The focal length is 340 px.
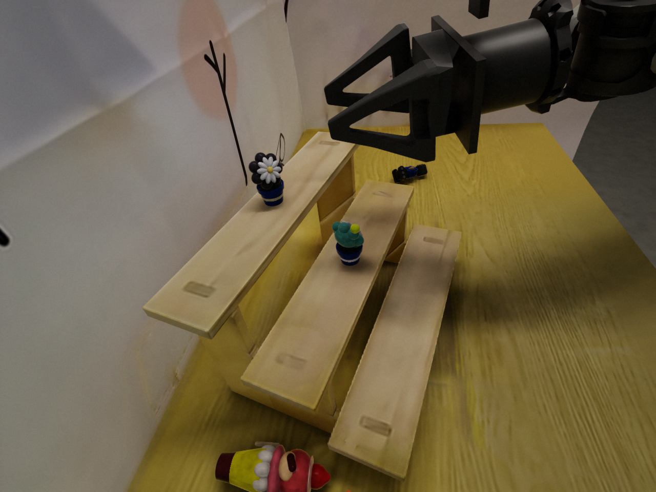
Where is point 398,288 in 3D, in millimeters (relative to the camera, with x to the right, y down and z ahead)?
(77, 46, 377)

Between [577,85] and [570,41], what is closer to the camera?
[570,41]

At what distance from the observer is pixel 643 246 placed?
56.56 inches

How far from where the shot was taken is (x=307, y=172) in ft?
1.157

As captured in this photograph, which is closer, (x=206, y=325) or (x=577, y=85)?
(x=206, y=325)

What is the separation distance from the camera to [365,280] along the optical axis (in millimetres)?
313

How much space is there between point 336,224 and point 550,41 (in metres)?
0.199

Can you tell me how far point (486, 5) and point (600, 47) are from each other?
9.2cm

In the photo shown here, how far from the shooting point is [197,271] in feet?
0.847

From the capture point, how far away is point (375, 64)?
0.908 ft

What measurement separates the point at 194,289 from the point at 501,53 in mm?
267

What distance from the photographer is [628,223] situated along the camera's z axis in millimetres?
1549

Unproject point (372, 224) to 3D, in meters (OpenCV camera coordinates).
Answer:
(0.049, -0.024, 0.373)

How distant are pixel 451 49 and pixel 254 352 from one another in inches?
10.46

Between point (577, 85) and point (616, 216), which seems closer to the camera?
point (577, 85)

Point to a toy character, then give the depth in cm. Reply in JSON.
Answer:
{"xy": [416, 171], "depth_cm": 61.5}

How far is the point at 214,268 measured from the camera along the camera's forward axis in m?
0.258

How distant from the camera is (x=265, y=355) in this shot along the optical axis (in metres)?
0.265
